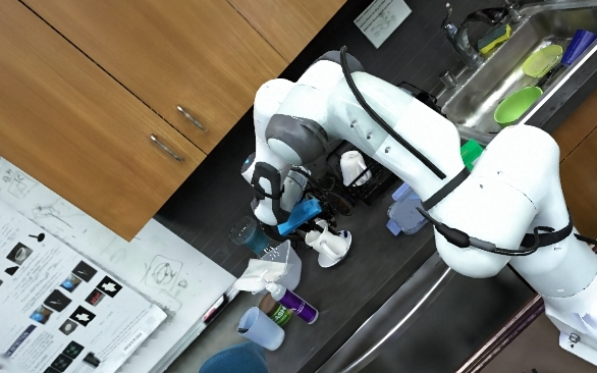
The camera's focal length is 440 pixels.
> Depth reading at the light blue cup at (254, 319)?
approx. 1.34 metres
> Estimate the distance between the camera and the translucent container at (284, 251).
approx. 1.54 metres
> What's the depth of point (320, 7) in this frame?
approx. 1.20 metres
